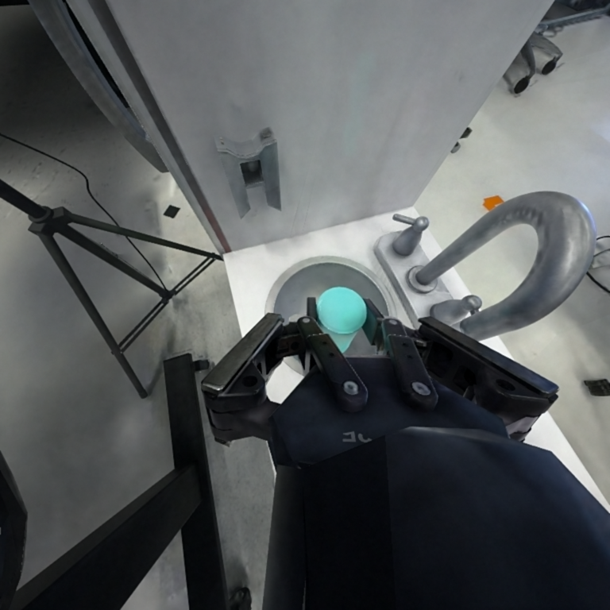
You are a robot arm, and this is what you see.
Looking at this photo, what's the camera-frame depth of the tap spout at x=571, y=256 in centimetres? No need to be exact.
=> 10
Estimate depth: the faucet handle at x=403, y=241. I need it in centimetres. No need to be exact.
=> 25
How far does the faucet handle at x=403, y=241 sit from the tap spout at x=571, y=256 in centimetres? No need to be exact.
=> 16
